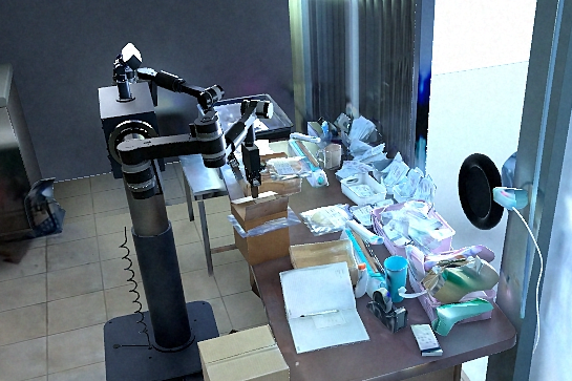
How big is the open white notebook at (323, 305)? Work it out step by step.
Physical size ≈ 24.5 cm
Opposite edges: (285, 313), (354, 300)
Size in the image = sqrt((354 - 285)^2 + (313 - 300)^2) = 70 px
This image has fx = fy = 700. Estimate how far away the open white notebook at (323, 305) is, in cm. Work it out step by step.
Distance = focal length * physical size / size in the image = 700 * 24.5 / 70 = 245.0 cm
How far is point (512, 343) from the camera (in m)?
2.280
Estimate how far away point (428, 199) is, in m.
2.898
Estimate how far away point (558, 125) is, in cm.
189.6
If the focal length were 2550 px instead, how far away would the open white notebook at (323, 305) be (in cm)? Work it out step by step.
Distance = focal length * physical size / size in the image = 2550 * 24.5 / 70 = 892.5 cm
